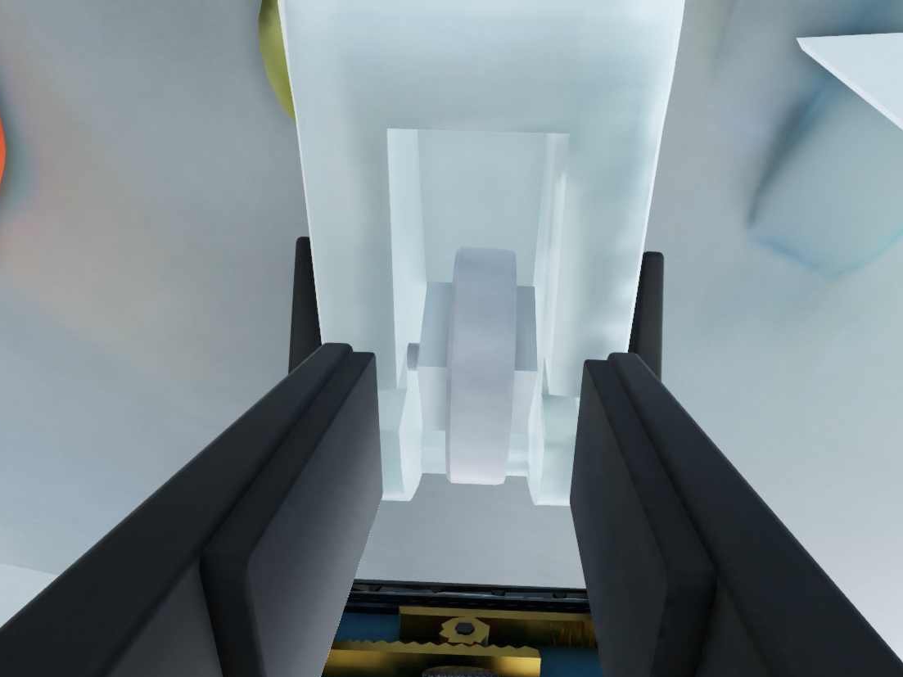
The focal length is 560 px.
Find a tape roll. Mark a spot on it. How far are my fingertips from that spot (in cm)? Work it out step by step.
Where the fingertips would meet: pixel (477, 430), depth ≈ 7.7 cm
Tape roll: pixel (492, 313), depth ≈ 7.7 cm
Forward = object depth − fingertip depth = 7.7 − 7.7 = 0.0 cm
Right of the fingertips ≈ 0.2 cm
Down from the fingertips ≈ -1.6 cm
Total distance = √(forward² + right² + down²) = √(0.0² + 0.2² + (-1.6)²) = 1.6 cm
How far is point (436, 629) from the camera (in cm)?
12.1
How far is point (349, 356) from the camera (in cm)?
7.0
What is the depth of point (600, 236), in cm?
7.6
